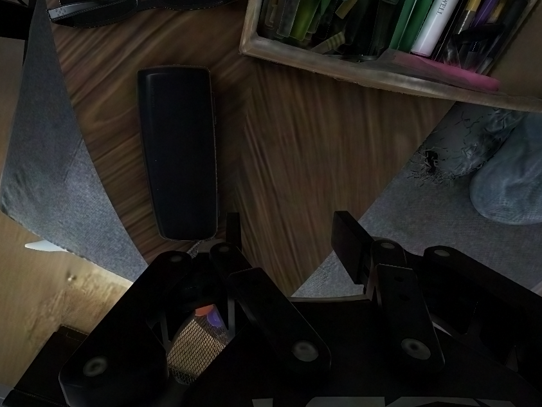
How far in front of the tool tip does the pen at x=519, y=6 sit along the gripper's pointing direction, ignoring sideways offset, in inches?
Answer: 3 in.
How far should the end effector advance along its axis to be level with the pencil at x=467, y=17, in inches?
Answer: Close to 3 in.
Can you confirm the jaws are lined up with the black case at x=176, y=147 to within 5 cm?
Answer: no
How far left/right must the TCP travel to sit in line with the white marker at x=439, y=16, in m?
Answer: Should be 0.11 m right.
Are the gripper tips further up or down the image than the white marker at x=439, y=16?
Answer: In the image, the gripper tips appear further down.
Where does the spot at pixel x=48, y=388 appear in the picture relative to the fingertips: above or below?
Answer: The spot at pixel x=48, y=388 appears below the fingertips in the picture.
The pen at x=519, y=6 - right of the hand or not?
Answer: yes
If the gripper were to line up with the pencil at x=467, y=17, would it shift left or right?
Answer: The answer is right.
